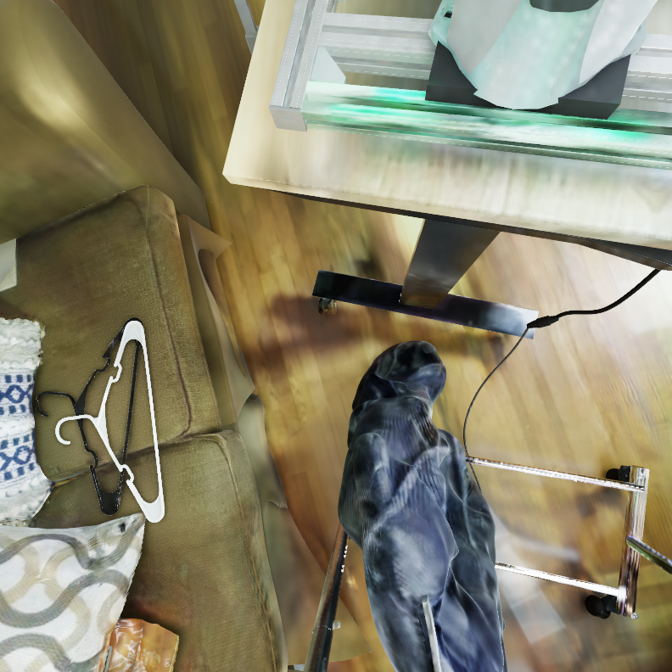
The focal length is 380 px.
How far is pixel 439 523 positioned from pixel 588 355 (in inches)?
36.35

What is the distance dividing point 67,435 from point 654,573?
1523mm

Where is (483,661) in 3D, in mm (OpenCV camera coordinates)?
(172, 385, 447)

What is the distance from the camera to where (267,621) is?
2.371 ft

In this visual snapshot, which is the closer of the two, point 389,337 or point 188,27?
point 389,337

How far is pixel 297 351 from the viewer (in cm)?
123.2

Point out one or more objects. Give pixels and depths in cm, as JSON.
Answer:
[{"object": "orange square", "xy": [141, 663], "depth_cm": 67.5}, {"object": "white hanger", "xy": [133, 328], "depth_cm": 77.6}, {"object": "black clothes hanger", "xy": [111, 507], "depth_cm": 75.0}]

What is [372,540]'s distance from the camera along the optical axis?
42.7 centimetres

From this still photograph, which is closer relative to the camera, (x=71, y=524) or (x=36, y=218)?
(x=71, y=524)

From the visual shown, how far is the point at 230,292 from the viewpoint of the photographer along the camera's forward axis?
50.40 inches

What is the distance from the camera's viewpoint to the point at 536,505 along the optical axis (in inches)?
43.59

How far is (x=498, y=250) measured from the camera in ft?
3.934

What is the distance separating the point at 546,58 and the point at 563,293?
3.168 ft

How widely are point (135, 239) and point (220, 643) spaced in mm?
835

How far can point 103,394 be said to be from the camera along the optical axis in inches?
30.61

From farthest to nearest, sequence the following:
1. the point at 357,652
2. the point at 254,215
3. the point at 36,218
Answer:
the point at 254,215
the point at 357,652
the point at 36,218

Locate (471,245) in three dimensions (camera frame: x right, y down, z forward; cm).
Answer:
(20.0, -13.4, 59.1)

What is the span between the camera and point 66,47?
2.274ft
